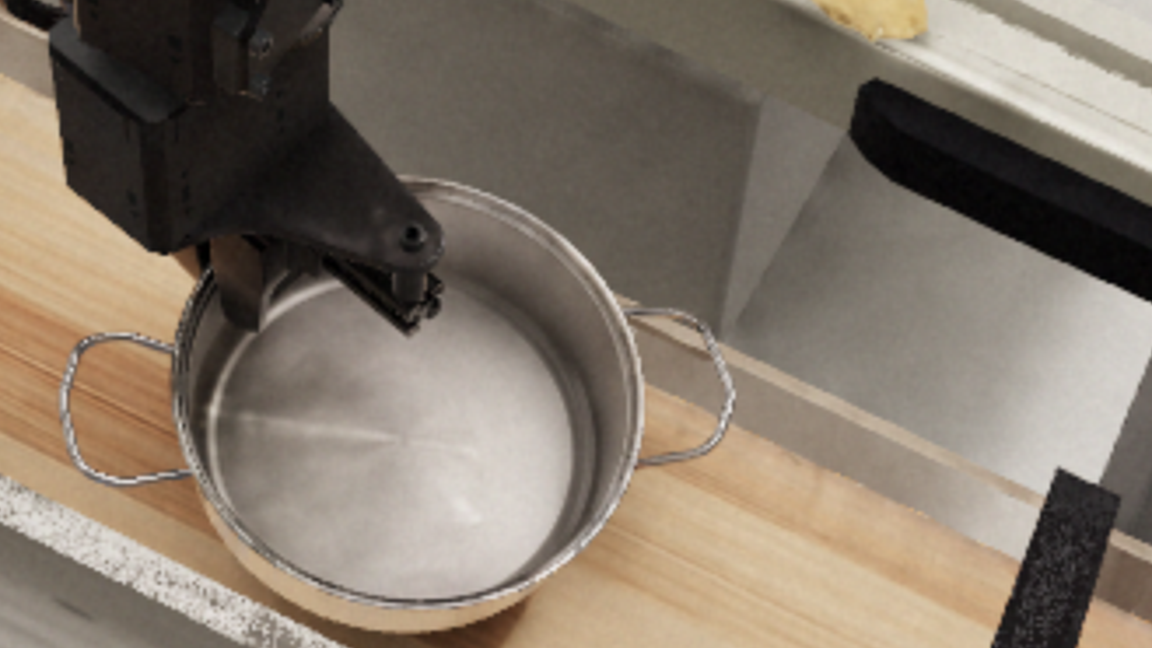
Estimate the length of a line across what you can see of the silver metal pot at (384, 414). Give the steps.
True span ≈ 9.8 cm
Opposite edges: (277, 591), (512, 203)
Span in pixels = √((512 − 277)² + (591 − 203)²) = 454 px
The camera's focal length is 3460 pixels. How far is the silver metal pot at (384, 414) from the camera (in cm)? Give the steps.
Depth = focal length × true span / span in pixels = 3460 × 9.8 / 454 = 74.7 cm
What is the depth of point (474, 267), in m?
0.755
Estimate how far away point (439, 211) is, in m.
0.738
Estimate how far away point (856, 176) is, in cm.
121.2
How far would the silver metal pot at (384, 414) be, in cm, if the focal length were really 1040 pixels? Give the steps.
Depth = focal length × true span / span in pixels = 1040 × 9.8 / 454 = 22.4 cm
